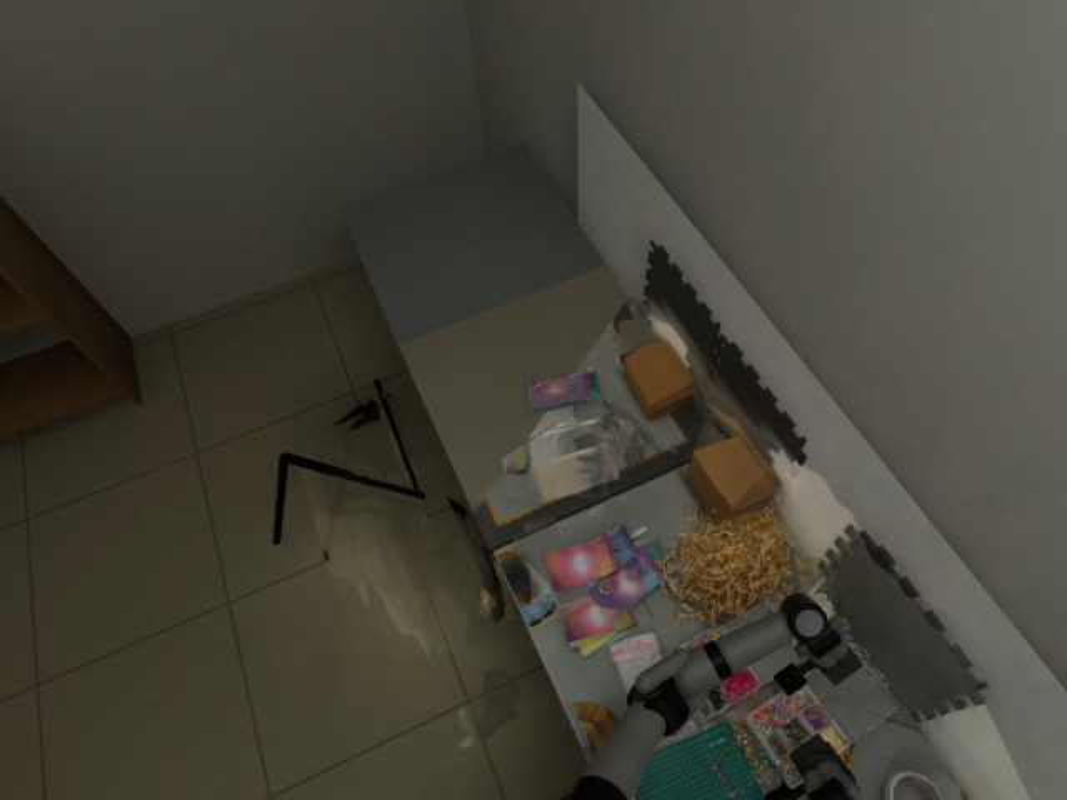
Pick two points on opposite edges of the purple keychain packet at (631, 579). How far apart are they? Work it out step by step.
Physical size ≈ 14.9 cm
Edges: (600, 605), (654, 561)
Apparent size = √((654 - 600)² + (605 - 561)²) = 70 px
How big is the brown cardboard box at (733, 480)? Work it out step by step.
Physical size ≈ 15.8 cm
Edges: (711, 445), (751, 509)
Apparent size = √((751 - 711)² + (509 - 445)²) = 75 px
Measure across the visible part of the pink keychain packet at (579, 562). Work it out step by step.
Physical size ≈ 14.7 cm
Edges: (548, 573), (613, 551)
Apparent size = √((613 - 548)² + (573 - 551)²) = 69 px
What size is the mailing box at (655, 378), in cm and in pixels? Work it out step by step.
Physical size ≈ 17.3 cm
Edges: (637, 348), (674, 408)
Apparent size = √((674 - 637)² + (408 - 348)²) = 70 px
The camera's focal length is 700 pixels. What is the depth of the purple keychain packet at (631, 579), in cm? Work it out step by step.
Distance = focal length × physical size / apparent size = 700 × 14.9 / 70 = 149.0 cm
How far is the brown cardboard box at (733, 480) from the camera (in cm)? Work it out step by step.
Distance = focal length × physical size / apparent size = 700 × 15.8 / 75 = 147.5 cm
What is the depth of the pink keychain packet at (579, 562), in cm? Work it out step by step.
Distance = focal length × physical size / apparent size = 700 × 14.7 / 69 = 149.1 cm
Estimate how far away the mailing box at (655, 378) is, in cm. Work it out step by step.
Distance = focal length × physical size / apparent size = 700 × 17.3 / 70 = 173.0 cm
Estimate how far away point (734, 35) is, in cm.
109.8
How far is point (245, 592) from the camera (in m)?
2.279
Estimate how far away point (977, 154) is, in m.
0.782
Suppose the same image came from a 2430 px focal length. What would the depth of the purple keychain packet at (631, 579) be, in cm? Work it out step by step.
Distance = focal length × physical size / apparent size = 2430 × 14.9 / 70 = 517.2 cm
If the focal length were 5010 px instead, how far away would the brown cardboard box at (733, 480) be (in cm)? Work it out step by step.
Distance = focal length × physical size / apparent size = 5010 × 15.8 / 75 = 1055.4 cm
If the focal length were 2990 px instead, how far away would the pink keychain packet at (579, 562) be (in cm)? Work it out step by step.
Distance = focal length × physical size / apparent size = 2990 × 14.7 / 69 = 637.0 cm
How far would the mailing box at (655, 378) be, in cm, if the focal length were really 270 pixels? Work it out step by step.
Distance = focal length × physical size / apparent size = 270 × 17.3 / 70 = 66.7 cm
